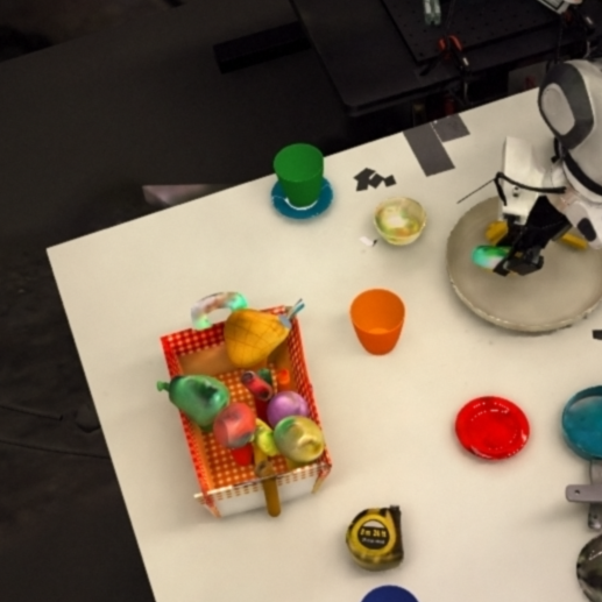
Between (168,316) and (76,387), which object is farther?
(76,387)

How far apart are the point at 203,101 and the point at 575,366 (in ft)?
5.509

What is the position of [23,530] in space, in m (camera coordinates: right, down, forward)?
(-0.568, 0.470, 2.475)

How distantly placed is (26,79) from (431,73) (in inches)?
61.53

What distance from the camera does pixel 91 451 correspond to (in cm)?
255.5

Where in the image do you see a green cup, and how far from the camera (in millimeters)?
(295, 165), 1914 millimeters

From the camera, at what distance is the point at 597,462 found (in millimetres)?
1607

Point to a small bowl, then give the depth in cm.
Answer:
[390,224], 188.5 cm

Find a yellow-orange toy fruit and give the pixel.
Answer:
[255,325]

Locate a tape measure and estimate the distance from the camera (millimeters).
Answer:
[379, 550], 1528 millimeters

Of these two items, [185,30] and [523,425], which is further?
[185,30]

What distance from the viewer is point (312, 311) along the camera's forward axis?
1805 mm

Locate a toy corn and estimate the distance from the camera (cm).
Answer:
(482, 259), 176.0 cm

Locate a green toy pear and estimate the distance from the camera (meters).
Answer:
(191,401), 1.583 meters

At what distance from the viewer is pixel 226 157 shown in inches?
119.15

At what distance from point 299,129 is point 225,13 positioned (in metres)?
0.493

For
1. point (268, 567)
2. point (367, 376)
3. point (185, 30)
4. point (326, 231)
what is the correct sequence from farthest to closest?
point (185, 30) → point (326, 231) → point (367, 376) → point (268, 567)

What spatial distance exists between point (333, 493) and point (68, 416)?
1.137 meters

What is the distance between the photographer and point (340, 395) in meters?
1.718

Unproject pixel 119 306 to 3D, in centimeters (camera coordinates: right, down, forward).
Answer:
(-27.6, 0.9, 183.6)

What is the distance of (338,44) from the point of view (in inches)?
81.66

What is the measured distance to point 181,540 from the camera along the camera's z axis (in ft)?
5.271

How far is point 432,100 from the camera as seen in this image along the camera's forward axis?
7.590 ft
